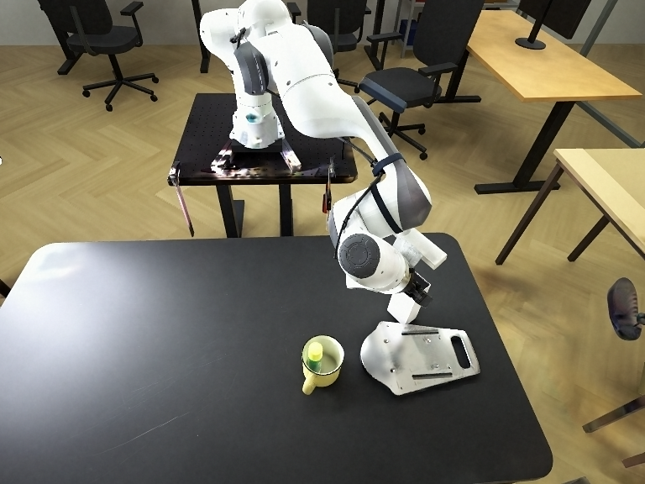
If I'm looking through this camera, how far away is the spot at (530, 263), in metres?
2.099 meters
From the camera, how far is the silver metal plate at (389, 363), in metres?
0.862 meters
Camera-to-spot at (301, 431) range, in metres?
0.772 meters
Which is farther away in this picture, the yellow cup at (336, 354) or the spot at (201, 94)?
the spot at (201, 94)
Are the camera and the spot at (392, 481) less than 0.4 meters apart?
no
Need the farther of the spot at (460, 275) and the spot at (191, 365) from the camera.
the spot at (460, 275)
